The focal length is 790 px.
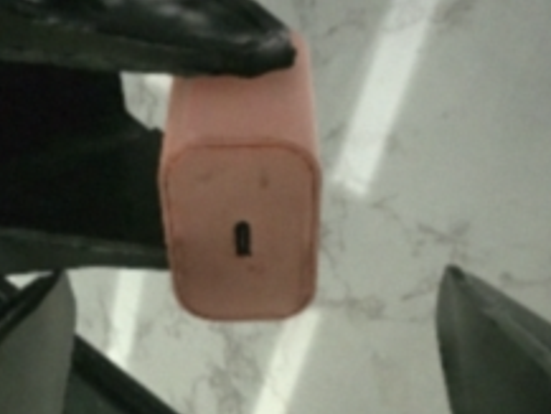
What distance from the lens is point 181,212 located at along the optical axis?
13.8cm

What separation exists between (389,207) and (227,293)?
0.225m

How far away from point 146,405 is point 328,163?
25.6cm

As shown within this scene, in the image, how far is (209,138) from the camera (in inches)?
5.09

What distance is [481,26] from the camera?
0.318m

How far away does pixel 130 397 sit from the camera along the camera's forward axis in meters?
0.548

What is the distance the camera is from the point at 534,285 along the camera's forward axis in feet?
1.102

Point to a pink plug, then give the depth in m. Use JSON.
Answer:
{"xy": [219, 186], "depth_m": 0.135}

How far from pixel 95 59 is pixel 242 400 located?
0.349 m

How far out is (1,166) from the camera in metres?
0.207

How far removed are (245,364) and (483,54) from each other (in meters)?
0.225

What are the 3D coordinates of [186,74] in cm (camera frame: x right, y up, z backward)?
(-1.6, 2.3, -14.6)

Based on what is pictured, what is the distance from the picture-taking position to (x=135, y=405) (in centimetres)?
54.8

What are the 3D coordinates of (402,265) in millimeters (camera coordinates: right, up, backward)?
(60, -28, -371)

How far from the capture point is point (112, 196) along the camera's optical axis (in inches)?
7.48
